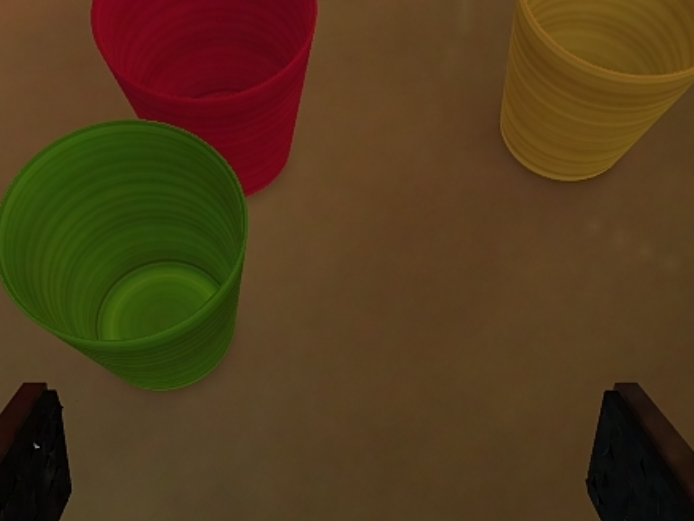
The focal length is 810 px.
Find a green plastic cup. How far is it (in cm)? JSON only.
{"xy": [150, 289], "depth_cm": 32.1}
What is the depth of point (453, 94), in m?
0.359
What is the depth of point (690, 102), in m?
0.358
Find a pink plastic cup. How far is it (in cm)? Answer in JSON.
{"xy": [219, 62], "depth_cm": 34.0}
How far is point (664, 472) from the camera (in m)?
0.120
